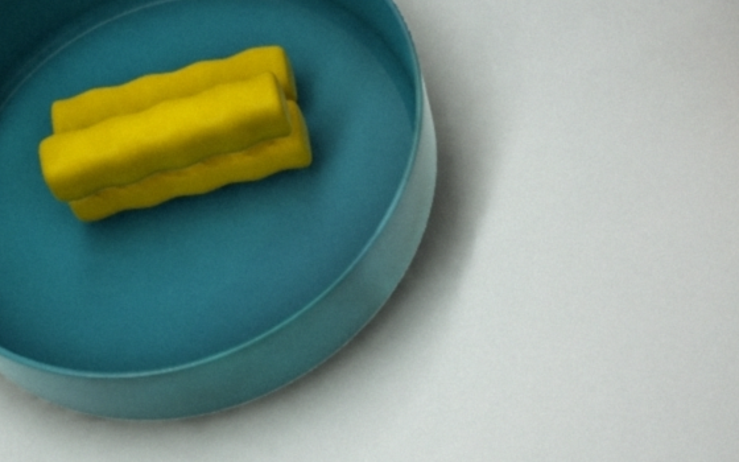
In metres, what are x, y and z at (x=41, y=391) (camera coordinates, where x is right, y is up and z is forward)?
(-0.067, -0.033, 0.666)

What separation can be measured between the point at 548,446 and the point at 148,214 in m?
0.106

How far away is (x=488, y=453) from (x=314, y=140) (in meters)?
0.085

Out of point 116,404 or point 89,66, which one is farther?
point 89,66

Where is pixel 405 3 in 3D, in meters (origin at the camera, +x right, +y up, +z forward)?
(0.008, 0.050, 0.708)

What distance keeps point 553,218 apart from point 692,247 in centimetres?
3.0

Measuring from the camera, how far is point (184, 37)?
2.340 feet

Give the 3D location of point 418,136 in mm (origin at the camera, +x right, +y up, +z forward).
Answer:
(10, 19, 657)

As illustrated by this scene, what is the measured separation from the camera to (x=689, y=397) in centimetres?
64.4

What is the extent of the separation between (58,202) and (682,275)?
0.451ft

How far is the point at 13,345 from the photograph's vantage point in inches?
26.90

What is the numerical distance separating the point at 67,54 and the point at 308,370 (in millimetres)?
104

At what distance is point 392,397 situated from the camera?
659 millimetres

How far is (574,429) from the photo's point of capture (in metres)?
0.646

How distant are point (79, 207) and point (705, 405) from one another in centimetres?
14.1

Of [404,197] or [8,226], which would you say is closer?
[404,197]

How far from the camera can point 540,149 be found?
681mm

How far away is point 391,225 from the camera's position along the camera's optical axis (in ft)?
2.135

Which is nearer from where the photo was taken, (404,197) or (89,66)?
(404,197)

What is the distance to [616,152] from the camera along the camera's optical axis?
677 millimetres

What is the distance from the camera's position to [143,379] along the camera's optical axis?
64.4cm
